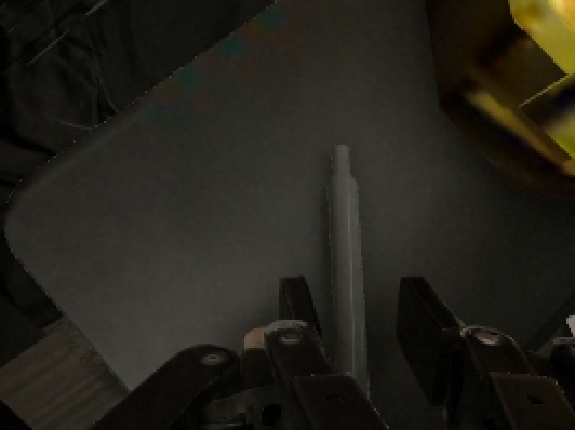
Input: I need to line up with the pen. How far sideways?
Output: Right by 0.1in
Input: Going by the picture from the wrist, should the gripper shift up or shift down to point at the surface at x=385, y=7?
Output: Up
Input: How far does the surface at x=241, y=247 sit from the gripper fingertips?
Output: 1.7in
Input: Is the surface at x=385, y=7 leftward or rightward of the gripper?
Output: Right
